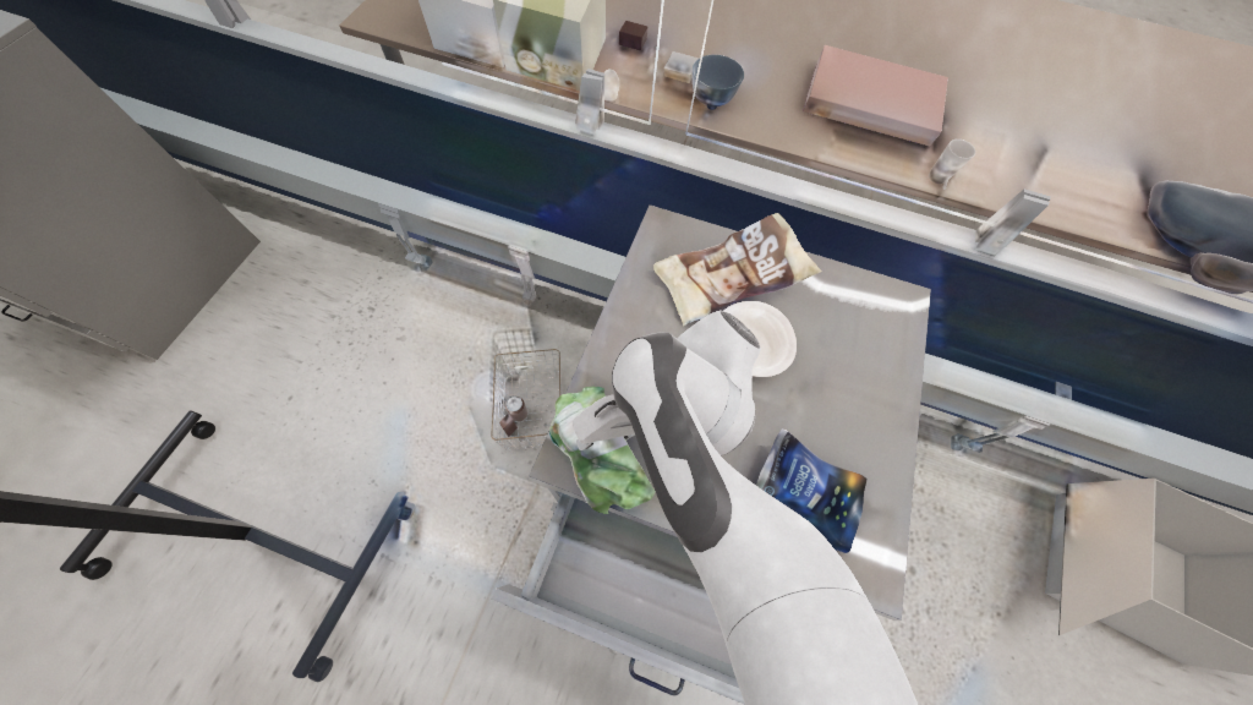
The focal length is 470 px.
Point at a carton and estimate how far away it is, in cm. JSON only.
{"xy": [1115, 568], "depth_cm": 129.3}
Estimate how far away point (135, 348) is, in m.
1.653
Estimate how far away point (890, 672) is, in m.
0.284
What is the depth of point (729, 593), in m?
0.344
